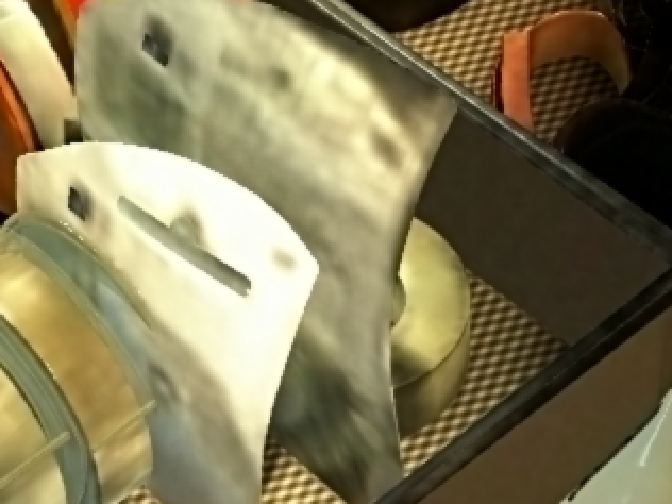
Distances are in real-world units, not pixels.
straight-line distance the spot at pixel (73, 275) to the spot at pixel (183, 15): 6.4 centimeters.
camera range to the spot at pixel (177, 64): 65.9 centimeters.
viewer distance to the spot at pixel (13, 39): 72.4 centimeters.
